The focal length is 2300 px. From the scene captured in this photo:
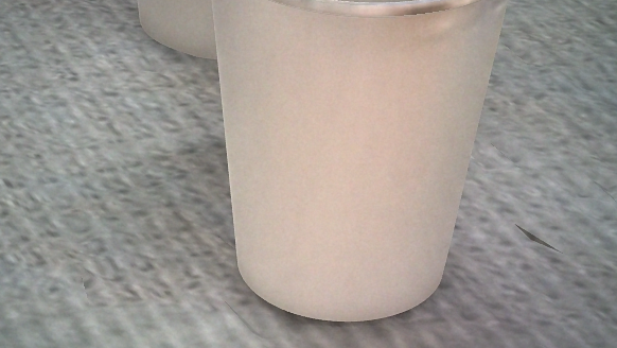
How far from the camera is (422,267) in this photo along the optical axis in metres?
0.540

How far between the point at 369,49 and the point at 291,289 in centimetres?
7.3

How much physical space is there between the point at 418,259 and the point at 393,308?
14mm

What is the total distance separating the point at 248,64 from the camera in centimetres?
50.7

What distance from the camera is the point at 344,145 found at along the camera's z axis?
508 millimetres

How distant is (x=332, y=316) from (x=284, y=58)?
0.239 ft

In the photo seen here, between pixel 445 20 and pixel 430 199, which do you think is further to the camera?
pixel 430 199

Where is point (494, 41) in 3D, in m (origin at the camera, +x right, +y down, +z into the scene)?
(0.042, -0.029, 0.514)

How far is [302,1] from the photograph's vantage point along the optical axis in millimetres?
484

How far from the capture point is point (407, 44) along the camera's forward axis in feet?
1.614

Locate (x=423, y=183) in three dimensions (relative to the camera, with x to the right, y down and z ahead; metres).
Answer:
(0.026, 0.002, 0.520)

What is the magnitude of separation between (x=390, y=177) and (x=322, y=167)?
0.051ft

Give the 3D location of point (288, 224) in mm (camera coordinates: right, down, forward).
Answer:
(-4, 12, 527)

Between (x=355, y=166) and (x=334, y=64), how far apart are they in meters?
0.028

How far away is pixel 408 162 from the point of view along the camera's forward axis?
1.685ft

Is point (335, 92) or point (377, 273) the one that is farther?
point (377, 273)

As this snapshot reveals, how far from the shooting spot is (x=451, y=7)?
487 millimetres

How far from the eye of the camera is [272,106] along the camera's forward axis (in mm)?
508

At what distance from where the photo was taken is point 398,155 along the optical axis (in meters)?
0.511

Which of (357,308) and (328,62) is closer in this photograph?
(328,62)
